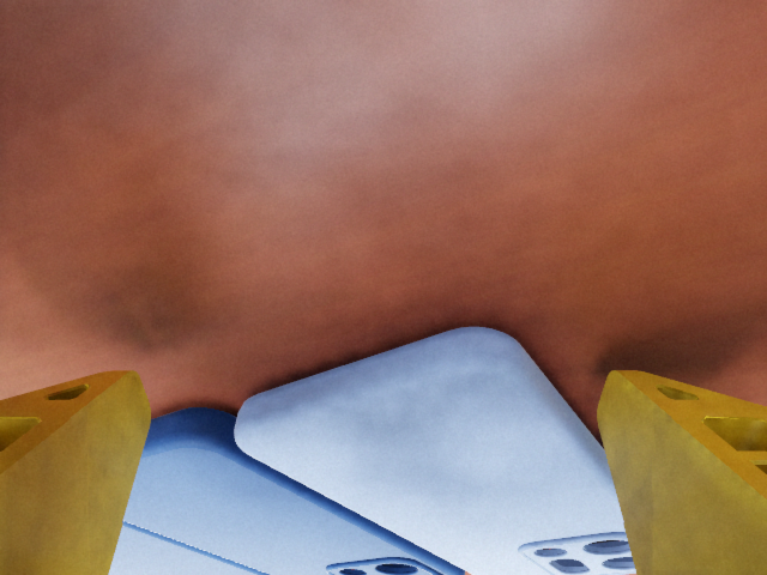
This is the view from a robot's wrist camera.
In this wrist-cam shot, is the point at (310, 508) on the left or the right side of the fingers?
left
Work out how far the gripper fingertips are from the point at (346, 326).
1.4 centimetres
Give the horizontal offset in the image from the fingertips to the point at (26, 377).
8.4 centimetres left
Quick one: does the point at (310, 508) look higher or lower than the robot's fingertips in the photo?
lower
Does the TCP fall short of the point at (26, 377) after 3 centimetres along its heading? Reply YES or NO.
NO
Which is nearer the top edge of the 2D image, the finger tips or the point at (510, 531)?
the finger tips
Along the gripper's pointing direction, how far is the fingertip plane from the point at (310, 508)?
1.5 centimetres
